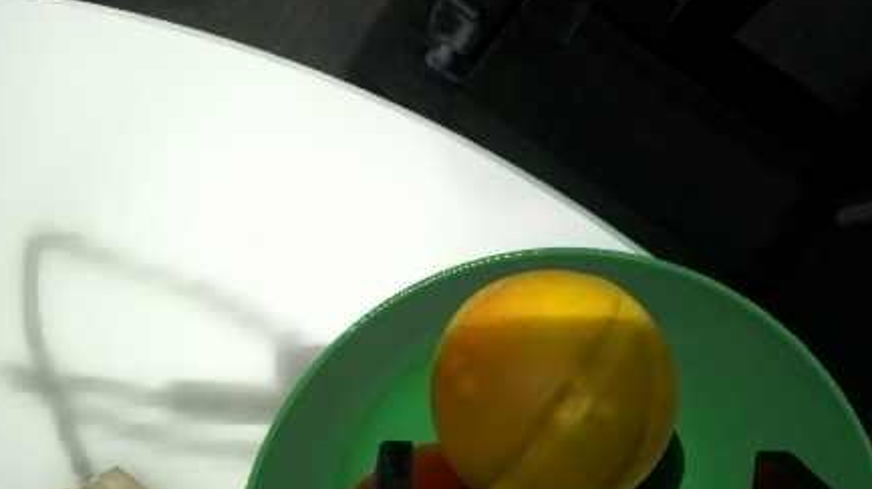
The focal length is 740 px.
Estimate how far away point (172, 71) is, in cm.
25.6
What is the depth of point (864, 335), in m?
0.994
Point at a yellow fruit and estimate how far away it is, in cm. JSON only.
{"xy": [552, 371], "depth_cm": 15.8}
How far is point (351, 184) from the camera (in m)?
0.254
